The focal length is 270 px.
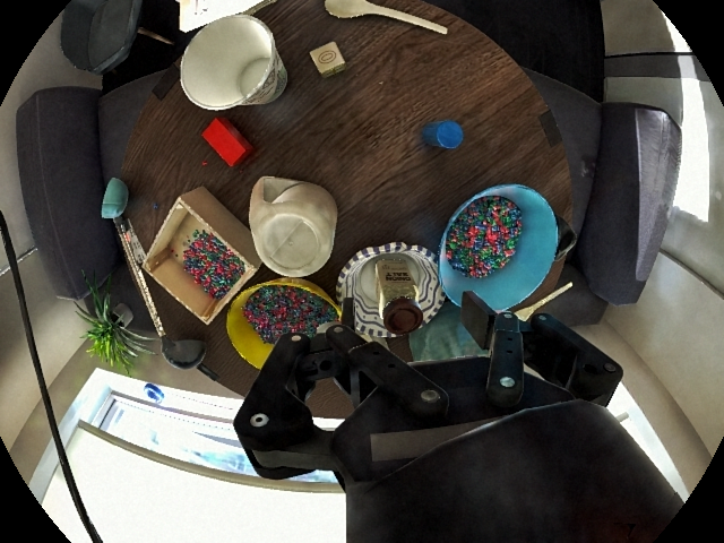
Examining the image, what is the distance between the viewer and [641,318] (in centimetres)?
93.6

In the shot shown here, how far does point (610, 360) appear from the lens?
0.073 metres

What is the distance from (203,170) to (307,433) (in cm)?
35.3

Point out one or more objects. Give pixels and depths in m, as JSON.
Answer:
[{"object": "blue bowl", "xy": [487, 243], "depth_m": 0.340}, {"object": "spoon", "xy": [344, 8], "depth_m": 0.214}, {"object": "potted plant", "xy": [114, 315], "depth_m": 0.858}, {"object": "jar", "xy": [397, 272], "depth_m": 0.337}, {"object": "paper cup", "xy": [224, 65], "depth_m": 0.205}, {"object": "red block", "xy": [222, 129], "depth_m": 0.255}]

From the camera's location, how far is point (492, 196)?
316 mm

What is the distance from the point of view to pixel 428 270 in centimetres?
36.4

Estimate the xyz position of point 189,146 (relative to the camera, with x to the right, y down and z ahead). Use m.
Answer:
(-0.227, -0.164, 0.285)

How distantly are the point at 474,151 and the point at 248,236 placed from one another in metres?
0.311

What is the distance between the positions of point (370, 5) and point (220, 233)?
323 millimetres

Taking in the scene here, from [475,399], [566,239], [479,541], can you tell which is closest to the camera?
[479,541]

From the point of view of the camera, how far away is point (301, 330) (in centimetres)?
40.2

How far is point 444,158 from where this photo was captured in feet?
1.021

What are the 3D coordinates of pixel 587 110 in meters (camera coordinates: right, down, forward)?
(1.018, -0.727, 0.782)

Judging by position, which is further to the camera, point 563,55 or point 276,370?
point 563,55

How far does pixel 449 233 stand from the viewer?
0.337 meters

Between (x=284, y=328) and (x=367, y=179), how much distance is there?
0.243 m

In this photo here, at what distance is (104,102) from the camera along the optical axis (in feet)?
2.221

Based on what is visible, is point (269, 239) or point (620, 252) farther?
point (620, 252)
